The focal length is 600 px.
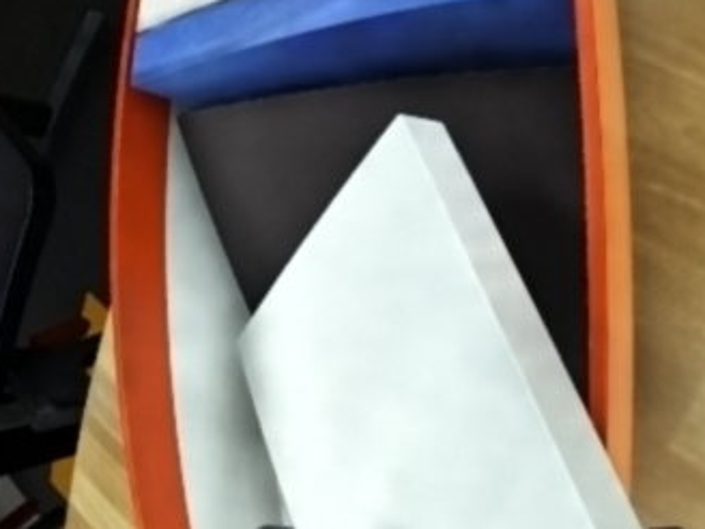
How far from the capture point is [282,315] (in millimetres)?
141

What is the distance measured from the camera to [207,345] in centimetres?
15.6

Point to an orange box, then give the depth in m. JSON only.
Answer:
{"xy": [185, 517], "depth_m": 0.142}

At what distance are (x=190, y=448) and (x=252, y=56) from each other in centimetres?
9.6

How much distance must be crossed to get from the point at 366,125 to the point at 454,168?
3.7 centimetres

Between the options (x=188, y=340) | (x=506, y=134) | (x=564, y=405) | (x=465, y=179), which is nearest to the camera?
(x=564, y=405)

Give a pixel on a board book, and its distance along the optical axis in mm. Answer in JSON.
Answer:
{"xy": [390, 355], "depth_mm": 104}

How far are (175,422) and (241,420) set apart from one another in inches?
1.05

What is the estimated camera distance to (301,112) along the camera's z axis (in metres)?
0.134

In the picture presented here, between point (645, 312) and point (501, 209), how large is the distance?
65 mm

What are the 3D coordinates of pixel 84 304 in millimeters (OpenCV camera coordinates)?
(-682, 88, 1410)

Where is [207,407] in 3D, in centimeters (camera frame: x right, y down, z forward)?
(-4.0, 3.7, 15.4)

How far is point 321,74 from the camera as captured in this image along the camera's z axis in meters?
0.131

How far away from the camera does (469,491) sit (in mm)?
87

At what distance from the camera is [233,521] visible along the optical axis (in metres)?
0.157

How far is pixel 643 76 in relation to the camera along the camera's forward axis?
0.160 meters

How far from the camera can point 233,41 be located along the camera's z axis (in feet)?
0.381

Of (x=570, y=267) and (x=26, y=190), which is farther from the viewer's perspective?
(x=26, y=190)

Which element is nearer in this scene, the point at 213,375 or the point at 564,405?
the point at 564,405
